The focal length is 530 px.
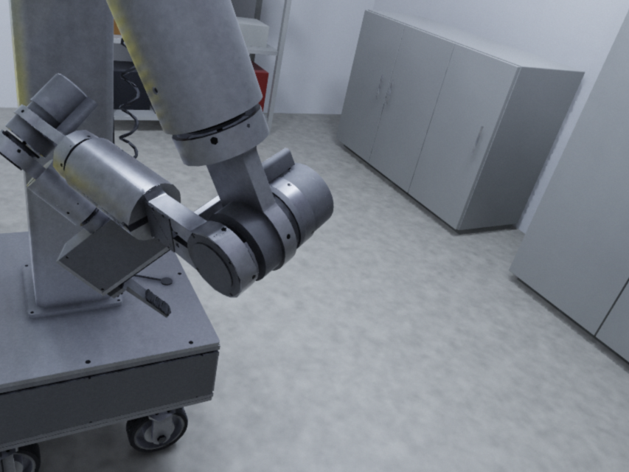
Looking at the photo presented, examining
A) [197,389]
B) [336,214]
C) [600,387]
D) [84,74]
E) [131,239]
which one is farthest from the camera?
[336,214]

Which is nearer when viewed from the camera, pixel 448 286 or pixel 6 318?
pixel 6 318

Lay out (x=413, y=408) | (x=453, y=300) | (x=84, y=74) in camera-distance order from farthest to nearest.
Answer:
(x=453, y=300)
(x=413, y=408)
(x=84, y=74)

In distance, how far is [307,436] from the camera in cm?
143.9

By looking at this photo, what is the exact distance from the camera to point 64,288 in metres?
1.06

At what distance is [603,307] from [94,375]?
1.83 m

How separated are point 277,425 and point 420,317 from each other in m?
0.79

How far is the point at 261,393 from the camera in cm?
153.8

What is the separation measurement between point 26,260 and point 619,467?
172.3 cm

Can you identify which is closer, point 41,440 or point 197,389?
point 41,440

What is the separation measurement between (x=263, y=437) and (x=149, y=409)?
1.346ft

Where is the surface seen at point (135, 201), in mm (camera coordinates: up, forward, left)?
(35, 522, 180)

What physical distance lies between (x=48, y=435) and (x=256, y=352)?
75.2 centimetres

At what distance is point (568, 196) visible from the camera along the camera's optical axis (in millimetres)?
2112

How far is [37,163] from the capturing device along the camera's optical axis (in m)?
0.62

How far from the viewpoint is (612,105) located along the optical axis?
193.3 cm

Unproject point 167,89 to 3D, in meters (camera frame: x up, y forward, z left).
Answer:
(0.121, 0.429, 0.121)

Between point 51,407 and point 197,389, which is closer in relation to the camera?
point 51,407

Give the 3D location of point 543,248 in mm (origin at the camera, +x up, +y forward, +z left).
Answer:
(-54, 2229, -948)

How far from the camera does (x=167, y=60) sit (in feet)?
1.36

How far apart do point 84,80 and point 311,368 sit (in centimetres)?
111.6

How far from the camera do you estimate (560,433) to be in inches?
64.98

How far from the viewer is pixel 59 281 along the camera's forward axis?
1.05 m
